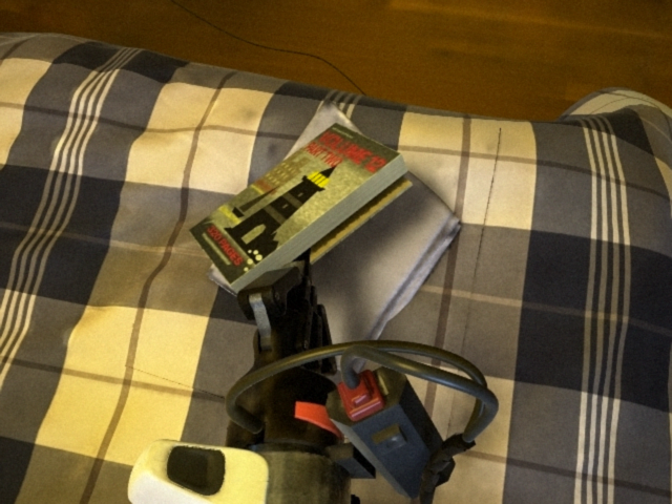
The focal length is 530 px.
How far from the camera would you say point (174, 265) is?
1.929ft

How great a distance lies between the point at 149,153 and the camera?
2.017 ft

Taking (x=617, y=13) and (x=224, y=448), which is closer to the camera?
(x=224, y=448)

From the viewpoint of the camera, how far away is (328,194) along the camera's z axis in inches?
16.78

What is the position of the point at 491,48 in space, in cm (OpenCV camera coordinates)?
(42.3, -55.1, 143.4)

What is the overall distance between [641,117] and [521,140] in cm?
22.0

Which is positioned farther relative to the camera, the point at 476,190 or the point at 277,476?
the point at 476,190

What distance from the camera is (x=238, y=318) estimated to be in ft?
1.82

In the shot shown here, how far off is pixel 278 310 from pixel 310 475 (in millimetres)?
104

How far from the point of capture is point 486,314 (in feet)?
1.75

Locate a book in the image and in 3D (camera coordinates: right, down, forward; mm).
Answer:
(310, 184), at (-22, -57, 447)

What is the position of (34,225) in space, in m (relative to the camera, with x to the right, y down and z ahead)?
(-0.355, -0.032, 0.623)

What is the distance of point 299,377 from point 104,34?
5.271 ft

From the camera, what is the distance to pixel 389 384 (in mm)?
262

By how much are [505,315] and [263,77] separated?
431mm

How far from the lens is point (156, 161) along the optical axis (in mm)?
612

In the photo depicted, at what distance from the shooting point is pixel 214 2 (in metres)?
1.59

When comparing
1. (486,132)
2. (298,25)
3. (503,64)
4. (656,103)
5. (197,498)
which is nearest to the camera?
(197,498)
